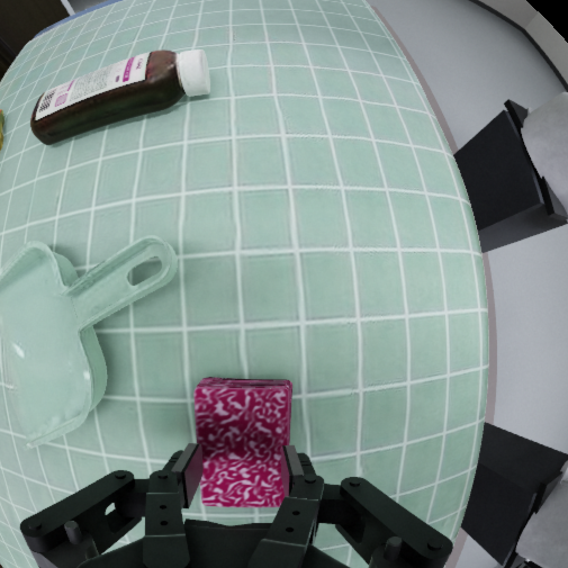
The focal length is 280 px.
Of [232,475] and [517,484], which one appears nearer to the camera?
[232,475]

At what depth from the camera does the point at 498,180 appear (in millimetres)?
296

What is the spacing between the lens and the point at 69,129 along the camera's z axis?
0.545 ft

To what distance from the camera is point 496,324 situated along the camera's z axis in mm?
960

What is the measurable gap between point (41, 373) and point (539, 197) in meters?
0.54

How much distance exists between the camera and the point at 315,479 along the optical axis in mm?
95

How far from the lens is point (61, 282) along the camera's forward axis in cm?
13.5

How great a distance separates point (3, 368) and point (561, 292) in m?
2.05

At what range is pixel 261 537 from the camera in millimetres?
61

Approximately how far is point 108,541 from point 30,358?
0.558 ft

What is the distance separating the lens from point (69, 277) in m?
0.15

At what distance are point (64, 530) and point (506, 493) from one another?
1.575ft

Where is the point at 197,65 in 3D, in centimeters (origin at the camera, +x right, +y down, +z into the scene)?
(-6.0, -16.9, 16.2)

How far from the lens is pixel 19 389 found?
145 millimetres

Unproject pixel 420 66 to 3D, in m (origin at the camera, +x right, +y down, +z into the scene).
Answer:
(0.814, -1.264, 1.156)

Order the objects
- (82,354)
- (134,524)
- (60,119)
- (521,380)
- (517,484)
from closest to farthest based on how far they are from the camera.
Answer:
(134,524) < (82,354) < (60,119) < (517,484) < (521,380)

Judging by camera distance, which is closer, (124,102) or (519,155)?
(124,102)
